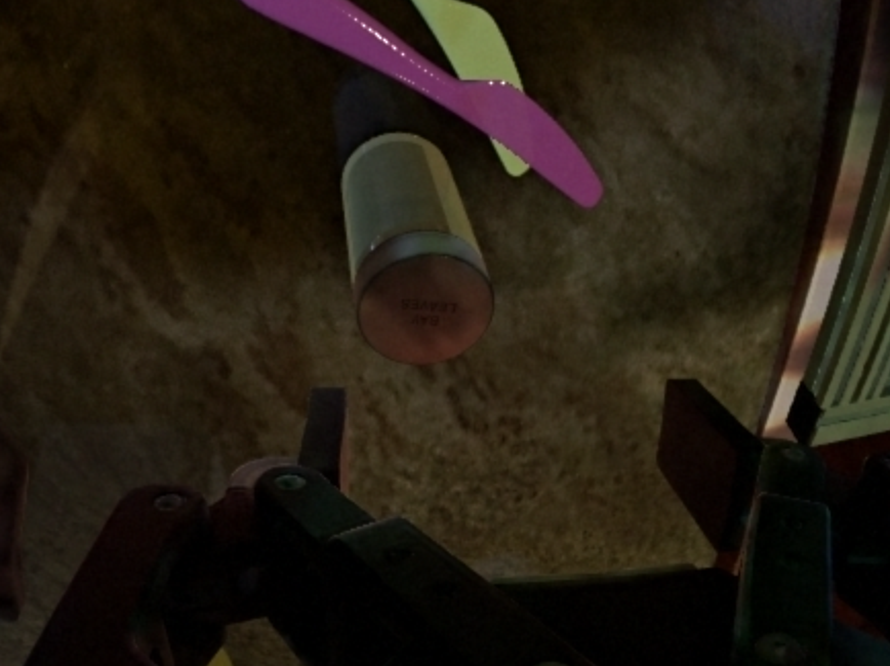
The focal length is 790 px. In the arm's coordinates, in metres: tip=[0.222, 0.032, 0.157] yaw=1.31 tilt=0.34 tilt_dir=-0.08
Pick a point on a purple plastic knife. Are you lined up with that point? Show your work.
Purple plastic knife: pixel (556, 152)
Going straight down, the gripper lands at: (412, 121)
Offset right in the image ≈ 0.058 m
Offset up in the image ≈ -0.010 m
Image right, in the arm's axes = (cos(yaw), sin(yaw)) = (cos(1.31), sin(1.31)) = (0.258, 0.966)
Image up, in the arm's axes = (-sin(yaw), cos(yaw)) = (-0.966, 0.258)
Move = offset right × image right + offset up × image up = 0.058 × (0.258, 0.966) + (-0.010) × (-0.966, 0.258) = (0.025, 0.053) m
New position = tip + move = (0.222, 0.032) + (0.025, 0.053) = (0.247, 0.085) m
Length of the move = √(0.025² + 0.053²) = 0.059 m
Lined up (within 0.02 m)? 0.059 ≥ 0.02, so no
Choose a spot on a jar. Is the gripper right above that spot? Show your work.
Jar: pixel (380, 193)
Going straight down, the gripper lands at: (412, 121)
Offset right in the image ≈ -0.017 m
Offset up in the image ≈ -0.006 m
Image right, in the arm's axes = (cos(yaw), sin(yaw)) = (cos(1.31), sin(1.31)) = (0.258, 0.966)
Image up, in the arm's axes = (-sin(yaw), cos(yaw)) = (-0.966, 0.258)
Move = offset right × image right + offset up × image up = -0.017 × (0.258, 0.966) + (-0.006) × (-0.966, 0.258) = (0.001, -0.018) m
New position = tip + move = (0.222, 0.032) + (0.001, -0.018) = (0.223, 0.014) m
Length of the move = √(0.001² + (-0.018)²) = 0.018 m
Lined up (within 0.02 m)? 0.018 < 0.02, so yes
